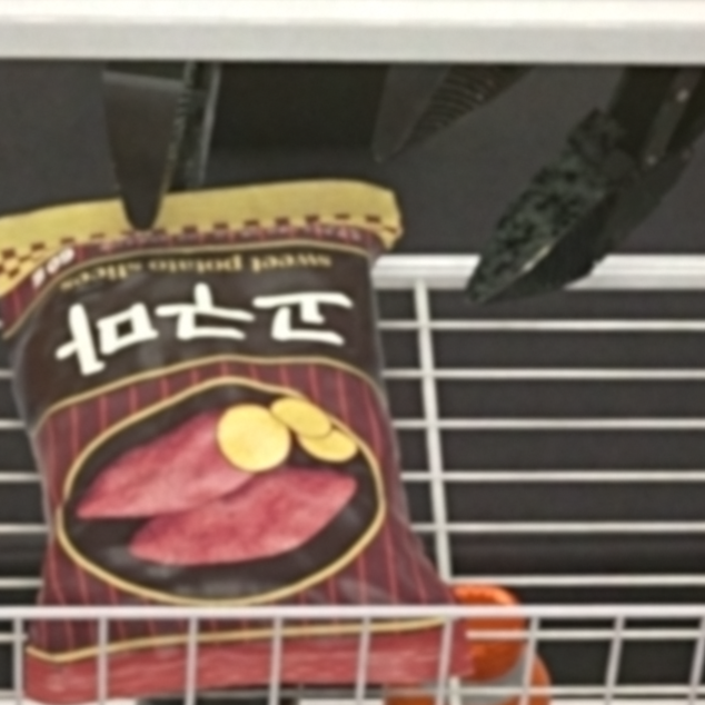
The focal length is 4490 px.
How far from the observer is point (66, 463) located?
4.865 ft

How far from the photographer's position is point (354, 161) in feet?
8.044

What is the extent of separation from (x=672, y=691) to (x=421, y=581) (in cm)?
10.2

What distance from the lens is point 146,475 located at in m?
1.465

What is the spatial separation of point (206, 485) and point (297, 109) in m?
0.993

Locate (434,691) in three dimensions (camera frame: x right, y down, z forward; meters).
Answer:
(0.027, 0.112, 1.490)

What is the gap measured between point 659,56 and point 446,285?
430mm

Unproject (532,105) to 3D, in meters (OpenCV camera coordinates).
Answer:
(0.100, -0.137, 2.491)

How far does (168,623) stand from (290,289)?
145 millimetres

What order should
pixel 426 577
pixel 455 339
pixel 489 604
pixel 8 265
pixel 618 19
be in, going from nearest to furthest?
pixel 618 19, pixel 426 577, pixel 8 265, pixel 489 604, pixel 455 339

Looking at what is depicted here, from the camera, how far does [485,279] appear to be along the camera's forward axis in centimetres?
153.9

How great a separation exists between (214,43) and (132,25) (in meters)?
0.023

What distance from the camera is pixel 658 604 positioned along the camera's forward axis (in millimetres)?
2291

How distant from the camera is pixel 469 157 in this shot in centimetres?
245.9

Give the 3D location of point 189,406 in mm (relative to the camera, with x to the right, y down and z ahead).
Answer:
(-54, 18, 1485)

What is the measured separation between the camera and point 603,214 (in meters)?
1.544

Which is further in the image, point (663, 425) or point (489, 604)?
point (489, 604)

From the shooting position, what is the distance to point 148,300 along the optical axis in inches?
59.92

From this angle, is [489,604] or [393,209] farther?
[489,604]

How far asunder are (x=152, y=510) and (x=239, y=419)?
0.150 feet

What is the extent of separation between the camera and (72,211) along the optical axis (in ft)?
5.191

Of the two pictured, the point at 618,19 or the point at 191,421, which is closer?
the point at 618,19

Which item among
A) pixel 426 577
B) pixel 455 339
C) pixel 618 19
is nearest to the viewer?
pixel 618 19
